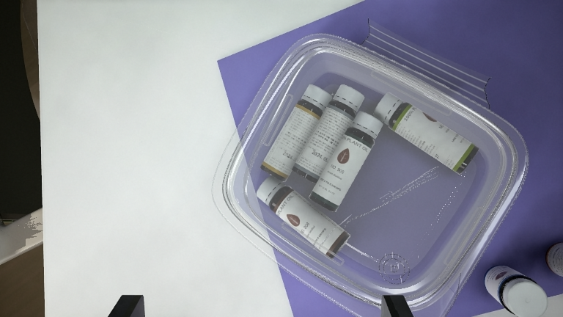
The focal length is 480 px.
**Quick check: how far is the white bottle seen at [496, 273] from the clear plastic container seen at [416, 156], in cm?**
Best guess: 9.7 cm.

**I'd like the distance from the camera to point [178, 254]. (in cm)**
Roughly 41.1 cm.

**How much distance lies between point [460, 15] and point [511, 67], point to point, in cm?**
Approximately 5.6 cm.

